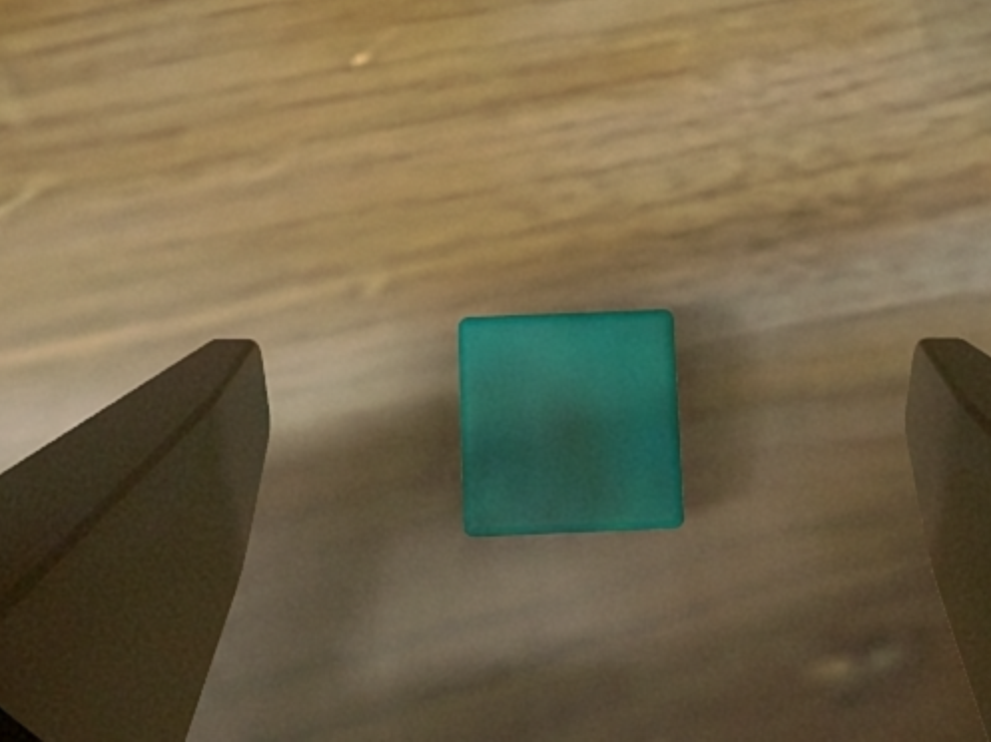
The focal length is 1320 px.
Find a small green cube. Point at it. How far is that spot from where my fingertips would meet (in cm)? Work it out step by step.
Where the fingertips would meet: at (587, 389), depth ≈ 12.4 cm
Small green cube: at (569, 395), depth ≈ 15.2 cm
Ahead = object depth - fingertip depth = 15.2 - 12.4 = 2.8 cm
Right of the fingertips ≈ -0.2 cm
Down from the fingertips ≈ 0.3 cm
Straight-line distance = sqrt(ahead^2 + right^2 + down^2) = sqrt(2.8^2 + (-0.2)^2 + 0.3^2) = 2.8 cm
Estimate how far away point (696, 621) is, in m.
0.17
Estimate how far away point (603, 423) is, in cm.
15.1
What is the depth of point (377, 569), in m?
0.17
